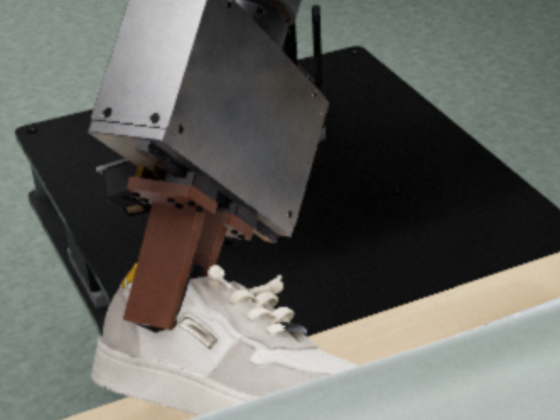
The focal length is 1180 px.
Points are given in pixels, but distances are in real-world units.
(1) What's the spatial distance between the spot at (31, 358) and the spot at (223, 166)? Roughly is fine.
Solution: approximately 117 cm
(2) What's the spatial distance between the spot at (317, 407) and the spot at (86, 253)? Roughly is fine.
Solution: approximately 80 cm
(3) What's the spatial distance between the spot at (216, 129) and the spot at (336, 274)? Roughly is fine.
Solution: approximately 60 cm
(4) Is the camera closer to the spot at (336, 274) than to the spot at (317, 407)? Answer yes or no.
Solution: no
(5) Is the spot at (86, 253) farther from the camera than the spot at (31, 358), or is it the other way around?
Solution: the spot at (31, 358)
